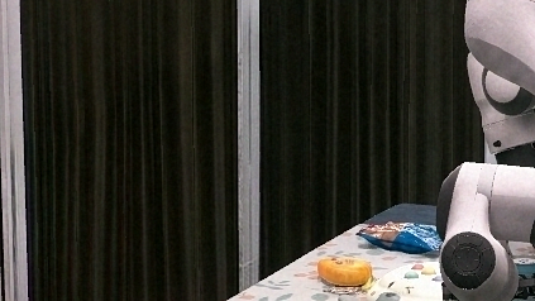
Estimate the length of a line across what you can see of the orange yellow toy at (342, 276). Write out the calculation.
Real size ≈ 8.1 cm
Edges: (321, 276), (372, 276)
Size in pixels = 372 − 321 = 51 px
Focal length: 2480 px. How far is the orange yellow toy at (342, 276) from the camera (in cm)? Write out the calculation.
Distance = focal length × real size / size in pixels = 2480 × 8.1 / 51 = 393.9 cm
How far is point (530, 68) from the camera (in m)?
3.171
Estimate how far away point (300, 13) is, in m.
4.475
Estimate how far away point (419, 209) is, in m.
4.423
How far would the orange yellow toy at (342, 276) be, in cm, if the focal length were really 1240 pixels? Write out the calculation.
Distance = focal length × real size / size in pixels = 1240 × 8.1 / 51 = 196.9 cm
